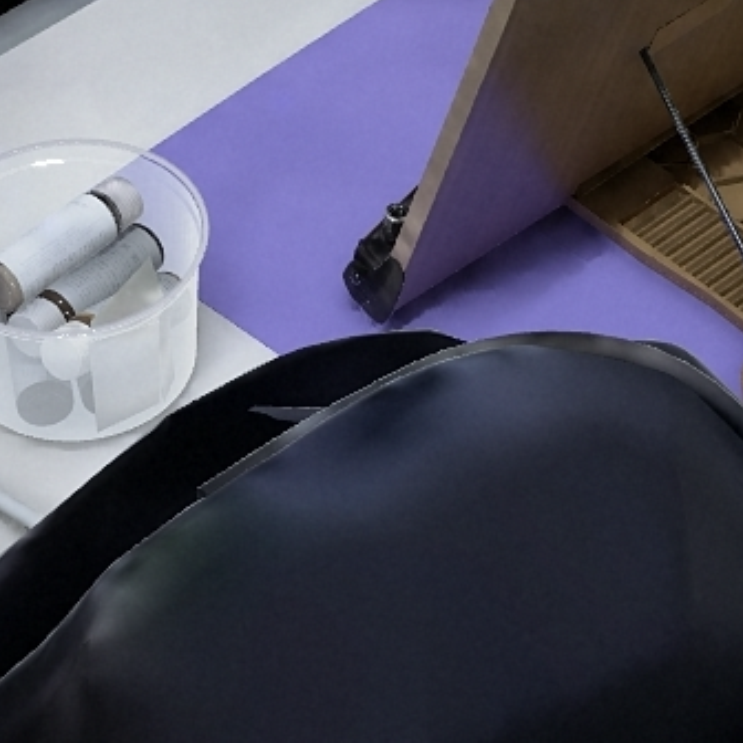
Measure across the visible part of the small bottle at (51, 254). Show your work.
Physical size ≈ 2.3 cm
Endpoints: (32, 227), (65, 274)
Apparent size = √((65 − 32)² + (274 − 227)²) = 57 px
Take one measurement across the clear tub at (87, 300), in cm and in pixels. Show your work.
Physical size ≈ 12.9 cm
Endpoints: (35, 144), (130, 428)
Apparent size = √((130 − 35)² + (428 − 144)²) = 299 px
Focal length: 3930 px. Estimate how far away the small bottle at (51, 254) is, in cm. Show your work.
Depth = focal length × physical size / apparent size = 3930 × 2.3 / 57 = 158.6 cm
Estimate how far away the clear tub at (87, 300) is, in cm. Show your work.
Depth = focal length × physical size / apparent size = 3930 × 12.9 / 299 = 169.6 cm
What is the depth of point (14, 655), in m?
0.997
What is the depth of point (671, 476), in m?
1.017
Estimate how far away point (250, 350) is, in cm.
166.4
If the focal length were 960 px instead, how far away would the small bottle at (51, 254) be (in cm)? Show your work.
Depth = focal length × physical size / apparent size = 960 × 2.3 / 57 = 38.7 cm
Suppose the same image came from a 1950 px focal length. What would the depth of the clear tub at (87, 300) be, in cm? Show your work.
Depth = focal length × physical size / apparent size = 1950 × 12.9 / 299 = 84.1 cm
